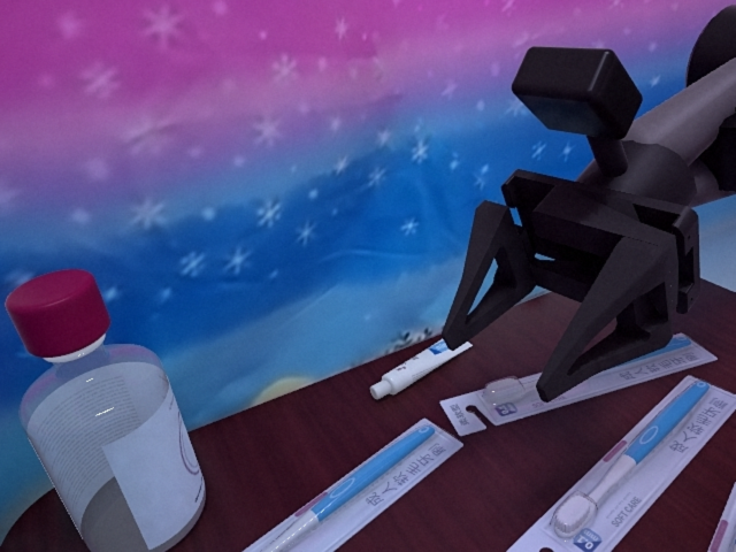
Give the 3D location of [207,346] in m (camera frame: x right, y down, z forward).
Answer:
(-0.118, 0.052, 0.417)

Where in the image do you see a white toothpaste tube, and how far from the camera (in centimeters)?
(430, 354), 48.6 centimeters

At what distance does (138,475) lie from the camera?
12.68 inches

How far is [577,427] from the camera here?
410 millimetres

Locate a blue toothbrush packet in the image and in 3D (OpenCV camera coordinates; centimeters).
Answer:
(392,466), at (1.7, 13.0, 38.8)

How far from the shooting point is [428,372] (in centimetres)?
47.5

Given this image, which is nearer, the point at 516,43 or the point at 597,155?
the point at 597,155

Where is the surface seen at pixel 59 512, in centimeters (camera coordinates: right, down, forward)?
(-21.5, 16.5, 39.5)

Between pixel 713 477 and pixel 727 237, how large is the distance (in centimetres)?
41.6

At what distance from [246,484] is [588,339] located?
26.1 cm

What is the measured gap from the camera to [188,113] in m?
0.317

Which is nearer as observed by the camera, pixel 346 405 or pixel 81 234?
pixel 81 234

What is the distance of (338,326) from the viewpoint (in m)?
0.483

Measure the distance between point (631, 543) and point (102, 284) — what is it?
1.143ft

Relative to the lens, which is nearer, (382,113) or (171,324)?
(171,324)

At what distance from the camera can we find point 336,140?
15.41 inches

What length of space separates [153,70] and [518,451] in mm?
333

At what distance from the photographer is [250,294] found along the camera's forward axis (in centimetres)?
40.8

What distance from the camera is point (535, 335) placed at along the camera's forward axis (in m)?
0.513

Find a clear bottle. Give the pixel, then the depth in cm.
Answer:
[99, 460], 30.7 cm
